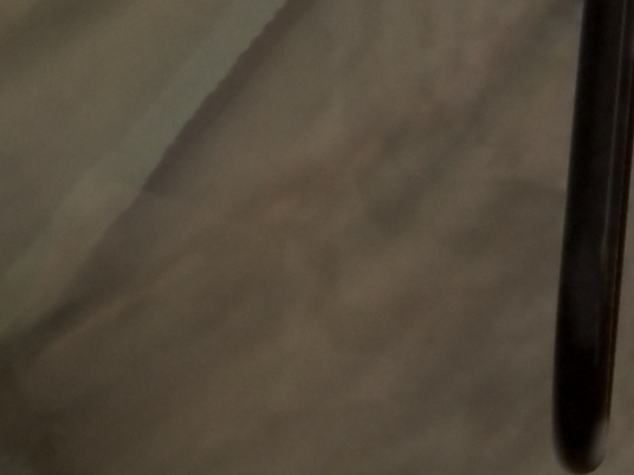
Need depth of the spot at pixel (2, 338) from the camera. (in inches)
17.4 inches.
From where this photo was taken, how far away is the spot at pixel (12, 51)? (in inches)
15.7 inches.
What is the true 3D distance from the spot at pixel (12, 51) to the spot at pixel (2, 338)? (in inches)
2.2 inches.
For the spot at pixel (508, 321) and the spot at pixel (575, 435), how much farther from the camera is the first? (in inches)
5.0 inches.
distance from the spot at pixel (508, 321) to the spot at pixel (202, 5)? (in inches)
4.7 inches.
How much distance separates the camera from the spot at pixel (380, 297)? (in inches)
18.9 inches.
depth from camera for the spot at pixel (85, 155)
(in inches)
16.5 inches.
